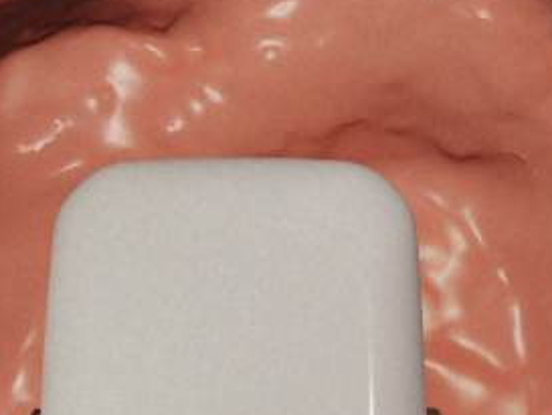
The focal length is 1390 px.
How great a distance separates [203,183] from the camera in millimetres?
146

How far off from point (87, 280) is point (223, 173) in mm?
18

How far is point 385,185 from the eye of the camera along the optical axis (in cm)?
14.9

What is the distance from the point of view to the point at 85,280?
142 millimetres

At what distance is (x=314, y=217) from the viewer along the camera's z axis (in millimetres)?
144

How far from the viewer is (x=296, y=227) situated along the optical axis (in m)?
0.144

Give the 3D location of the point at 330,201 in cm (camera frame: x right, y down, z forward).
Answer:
(0.6, -0.1, 14.5)

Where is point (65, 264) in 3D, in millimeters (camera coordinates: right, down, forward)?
(-22, 6, 144)

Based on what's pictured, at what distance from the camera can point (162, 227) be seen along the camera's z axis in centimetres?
14.4

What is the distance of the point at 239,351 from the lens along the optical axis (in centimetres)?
14.0

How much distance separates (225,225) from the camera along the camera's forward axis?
144 millimetres

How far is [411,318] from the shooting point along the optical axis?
0.473 ft

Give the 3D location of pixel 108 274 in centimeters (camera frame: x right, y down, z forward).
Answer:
(-1.7, 0.7, 14.2)
